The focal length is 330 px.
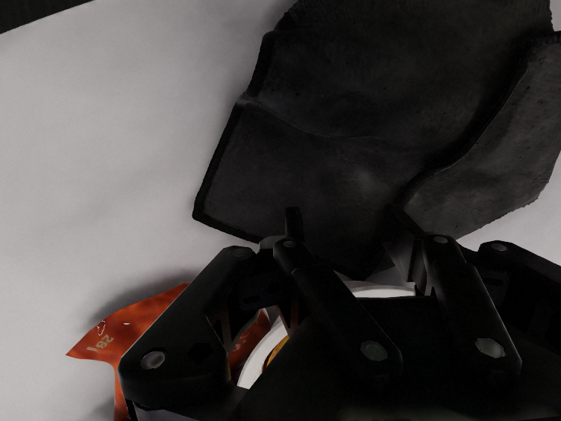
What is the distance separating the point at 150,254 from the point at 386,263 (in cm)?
15.9

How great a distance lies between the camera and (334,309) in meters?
0.08

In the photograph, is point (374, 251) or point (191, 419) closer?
point (191, 419)

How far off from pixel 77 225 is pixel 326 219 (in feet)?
0.52

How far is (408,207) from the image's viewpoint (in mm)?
213

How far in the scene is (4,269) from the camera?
212 millimetres

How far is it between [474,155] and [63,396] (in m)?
0.32

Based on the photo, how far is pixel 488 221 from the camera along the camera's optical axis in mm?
222

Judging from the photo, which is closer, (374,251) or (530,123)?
(530,123)

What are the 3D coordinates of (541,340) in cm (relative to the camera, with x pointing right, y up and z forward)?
(8.1, -4.1, 10.3)

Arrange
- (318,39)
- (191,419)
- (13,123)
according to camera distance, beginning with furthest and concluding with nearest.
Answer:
(13,123), (318,39), (191,419)

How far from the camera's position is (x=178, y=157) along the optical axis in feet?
0.67

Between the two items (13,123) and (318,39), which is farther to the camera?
(13,123)

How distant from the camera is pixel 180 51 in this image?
18.5cm

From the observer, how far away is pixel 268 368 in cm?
7.5

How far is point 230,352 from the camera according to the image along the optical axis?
107mm

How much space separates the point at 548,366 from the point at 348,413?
0.05m

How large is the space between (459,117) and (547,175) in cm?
8.5

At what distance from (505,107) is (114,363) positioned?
0.864 ft

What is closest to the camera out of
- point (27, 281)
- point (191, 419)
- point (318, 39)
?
point (191, 419)

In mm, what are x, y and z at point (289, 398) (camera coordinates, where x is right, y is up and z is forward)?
(2, -38, 67)

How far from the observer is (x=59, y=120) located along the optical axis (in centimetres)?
18.9

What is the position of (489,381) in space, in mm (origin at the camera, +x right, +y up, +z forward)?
(42, -34, 67)
